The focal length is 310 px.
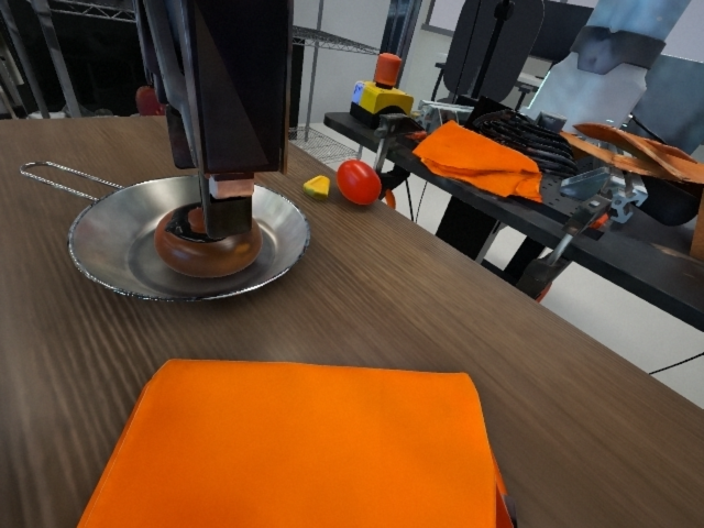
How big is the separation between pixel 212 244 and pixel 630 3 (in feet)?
2.089

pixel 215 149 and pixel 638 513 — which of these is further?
pixel 638 513

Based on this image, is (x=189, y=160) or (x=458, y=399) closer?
(x=458, y=399)

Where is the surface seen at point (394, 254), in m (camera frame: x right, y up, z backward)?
(0.035, 0.008, -0.260)

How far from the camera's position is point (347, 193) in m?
0.299

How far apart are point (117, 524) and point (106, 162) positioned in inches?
11.61

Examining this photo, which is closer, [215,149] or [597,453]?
[215,149]

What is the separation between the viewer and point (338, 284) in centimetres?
21.9

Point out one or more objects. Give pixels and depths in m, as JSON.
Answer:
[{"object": "orange folded cloth", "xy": [517, 171], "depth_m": 0.405}, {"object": "clamp", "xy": [587, 213], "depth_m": 0.294}, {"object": "yellow emergency stop box", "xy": [373, 95], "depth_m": 0.493}, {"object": "black cable coil", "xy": [527, 129], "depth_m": 0.467}]

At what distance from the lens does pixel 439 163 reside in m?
0.413

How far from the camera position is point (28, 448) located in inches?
4.58

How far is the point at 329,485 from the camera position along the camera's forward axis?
0.114 meters

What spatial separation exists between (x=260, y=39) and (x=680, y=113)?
44.11 inches

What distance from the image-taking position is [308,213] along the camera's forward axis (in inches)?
11.12

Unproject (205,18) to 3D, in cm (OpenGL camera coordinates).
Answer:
(-4.1, 6.8, -8.6)

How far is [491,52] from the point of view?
0.747 metres

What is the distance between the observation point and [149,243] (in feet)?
0.691

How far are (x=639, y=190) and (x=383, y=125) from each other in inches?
12.22
